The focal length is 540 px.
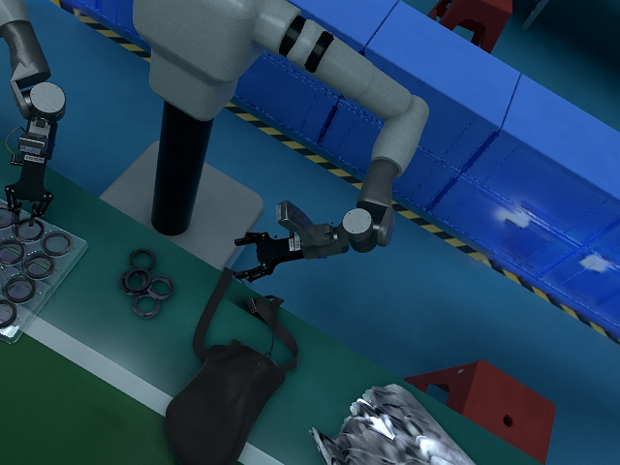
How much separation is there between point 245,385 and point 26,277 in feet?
1.635

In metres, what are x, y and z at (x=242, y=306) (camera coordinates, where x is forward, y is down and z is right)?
(1.224, 0.169, -0.154)

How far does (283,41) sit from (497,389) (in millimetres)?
1201

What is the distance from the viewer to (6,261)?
1102 millimetres

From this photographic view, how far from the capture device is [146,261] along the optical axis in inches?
47.63

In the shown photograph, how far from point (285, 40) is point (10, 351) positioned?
2.620 ft

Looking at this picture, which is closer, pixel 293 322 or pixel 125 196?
pixel 293 322

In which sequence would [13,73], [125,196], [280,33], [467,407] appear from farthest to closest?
[125,196]
[467,407]
[13,73]
[280,33]

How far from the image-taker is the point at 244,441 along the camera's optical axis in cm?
105.2

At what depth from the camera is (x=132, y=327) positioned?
112.5 centimetres

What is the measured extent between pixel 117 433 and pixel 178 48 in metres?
0.768

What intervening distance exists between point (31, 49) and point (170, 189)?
1.774ft

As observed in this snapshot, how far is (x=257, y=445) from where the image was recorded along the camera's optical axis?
1082 mm

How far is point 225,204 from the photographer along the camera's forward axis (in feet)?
6.273

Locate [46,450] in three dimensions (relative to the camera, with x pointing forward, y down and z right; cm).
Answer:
(96.8, 39.3, -47.5)

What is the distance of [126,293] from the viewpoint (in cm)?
115.3

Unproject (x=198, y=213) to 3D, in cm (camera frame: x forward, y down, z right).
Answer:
(186.0, -6.5, -38.8)

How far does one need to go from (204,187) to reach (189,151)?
50.7 cm

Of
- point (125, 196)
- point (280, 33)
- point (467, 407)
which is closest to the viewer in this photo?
point (280, 33)

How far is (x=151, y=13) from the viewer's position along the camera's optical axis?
1.066 meters

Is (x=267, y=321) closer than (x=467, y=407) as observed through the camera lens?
Yes

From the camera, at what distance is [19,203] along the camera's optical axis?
1.115m

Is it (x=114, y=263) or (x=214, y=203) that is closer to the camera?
(x=114, y=263)
